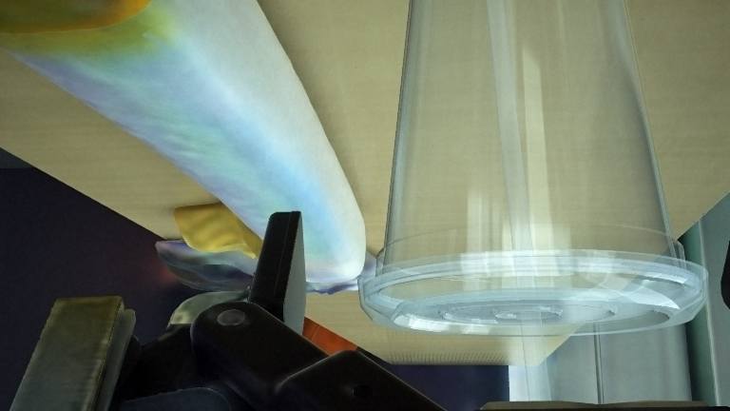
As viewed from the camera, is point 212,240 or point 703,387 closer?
point 212,240

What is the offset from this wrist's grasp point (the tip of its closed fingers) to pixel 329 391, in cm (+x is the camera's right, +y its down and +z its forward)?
(-3.5, 1.8, -8.0)

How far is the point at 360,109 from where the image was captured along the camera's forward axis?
40.0 centimetres

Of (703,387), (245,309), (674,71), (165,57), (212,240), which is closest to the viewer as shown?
(245,309)

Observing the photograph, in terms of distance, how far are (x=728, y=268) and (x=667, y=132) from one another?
0.947 feet

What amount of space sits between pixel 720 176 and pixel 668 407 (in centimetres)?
45.0

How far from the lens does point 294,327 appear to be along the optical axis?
0.451 ft

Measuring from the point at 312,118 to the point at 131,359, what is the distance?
270 mm

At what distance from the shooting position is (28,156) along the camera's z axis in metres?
0.48

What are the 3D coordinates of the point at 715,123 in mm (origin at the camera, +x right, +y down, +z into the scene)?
(186, -44, 412)

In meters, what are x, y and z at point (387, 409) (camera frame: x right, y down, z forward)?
(0.003, 0.023, 0.089)

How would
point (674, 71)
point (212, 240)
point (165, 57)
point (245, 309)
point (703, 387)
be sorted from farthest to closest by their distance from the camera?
point (703, 387) → point (212, 240) → point (674, 71) → point (165, 57) → point (245, 309)

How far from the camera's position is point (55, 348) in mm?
100

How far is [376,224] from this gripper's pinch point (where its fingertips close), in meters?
0.47

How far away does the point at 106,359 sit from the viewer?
3.94 inches

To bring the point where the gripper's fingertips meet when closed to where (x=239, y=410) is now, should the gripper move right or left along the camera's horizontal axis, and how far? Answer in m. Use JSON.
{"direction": "left", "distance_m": 0.050}

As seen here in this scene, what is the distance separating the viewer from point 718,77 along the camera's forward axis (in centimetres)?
35.7

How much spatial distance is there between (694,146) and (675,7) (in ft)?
0.56

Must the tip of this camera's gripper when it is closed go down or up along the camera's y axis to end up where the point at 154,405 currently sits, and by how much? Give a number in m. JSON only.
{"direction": "down", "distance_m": 0.025}

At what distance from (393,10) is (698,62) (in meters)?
0.14

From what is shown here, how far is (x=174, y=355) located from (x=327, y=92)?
0.28m

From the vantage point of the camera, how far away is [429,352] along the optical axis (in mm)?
1954

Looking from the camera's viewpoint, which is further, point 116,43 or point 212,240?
point 212,240

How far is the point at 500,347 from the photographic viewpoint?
70.54 inches

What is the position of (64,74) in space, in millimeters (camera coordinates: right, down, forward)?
(-81, -35, 210)

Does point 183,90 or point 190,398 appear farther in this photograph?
point 183,90

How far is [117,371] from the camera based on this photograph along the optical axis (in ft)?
0.33
